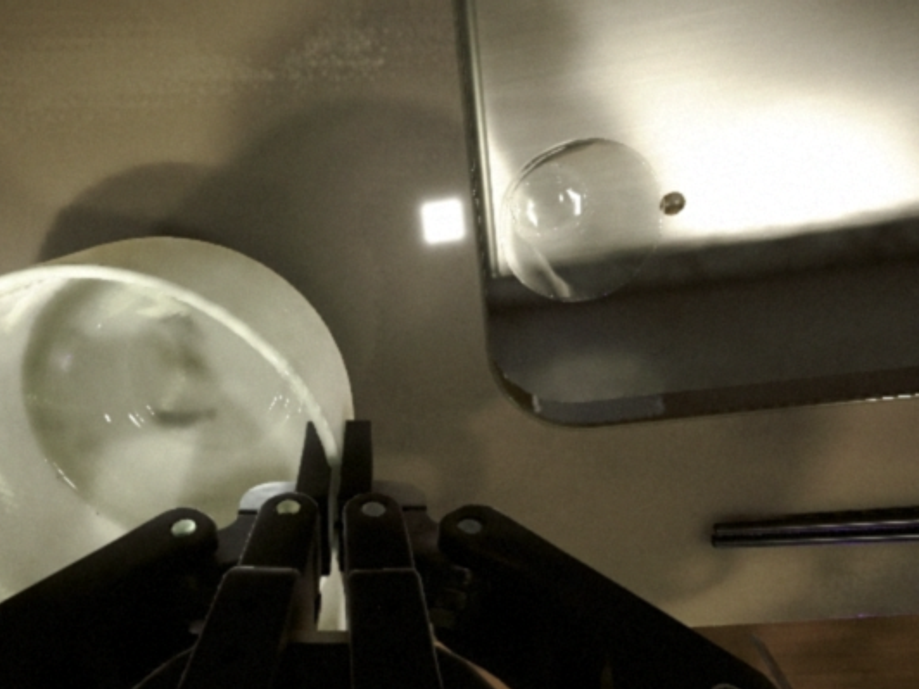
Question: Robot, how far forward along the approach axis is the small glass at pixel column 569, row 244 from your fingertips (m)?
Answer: 0.209 metres

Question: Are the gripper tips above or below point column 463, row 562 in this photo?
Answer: above

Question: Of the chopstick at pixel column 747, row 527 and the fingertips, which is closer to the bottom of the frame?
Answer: the chopstick at pixel column 747, row 527

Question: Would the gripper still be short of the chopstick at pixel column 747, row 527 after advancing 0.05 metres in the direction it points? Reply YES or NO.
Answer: NO

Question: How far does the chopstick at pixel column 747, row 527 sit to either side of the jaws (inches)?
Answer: right by 5.6 inches

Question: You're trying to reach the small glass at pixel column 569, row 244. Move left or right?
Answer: right

